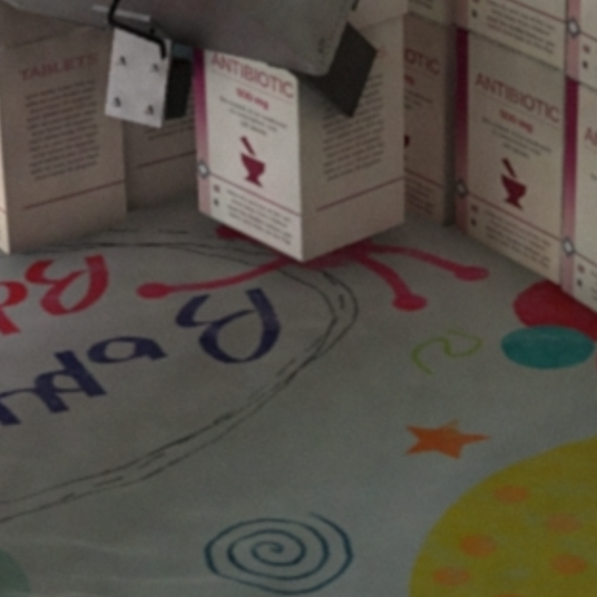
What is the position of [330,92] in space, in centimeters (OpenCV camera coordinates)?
(1.2, -8.1, 94.1)

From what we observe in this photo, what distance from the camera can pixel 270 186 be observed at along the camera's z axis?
3.236ft

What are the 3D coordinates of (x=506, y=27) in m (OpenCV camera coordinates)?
(0.084, -0.109, 0.963)

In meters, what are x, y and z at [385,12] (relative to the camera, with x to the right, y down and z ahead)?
(0.035, -0.116, 0.967)

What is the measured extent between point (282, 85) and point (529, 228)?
120 millimetres

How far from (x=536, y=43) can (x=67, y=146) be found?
0.21m

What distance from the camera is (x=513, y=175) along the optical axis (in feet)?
3.24

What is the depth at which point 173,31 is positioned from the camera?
0.90 metres

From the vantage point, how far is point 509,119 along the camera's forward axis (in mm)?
979

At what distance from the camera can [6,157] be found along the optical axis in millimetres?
1000

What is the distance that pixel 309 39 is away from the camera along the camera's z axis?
0.86 meters

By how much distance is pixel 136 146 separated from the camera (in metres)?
1.05

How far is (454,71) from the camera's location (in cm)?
100.3

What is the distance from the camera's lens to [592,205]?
0.94m
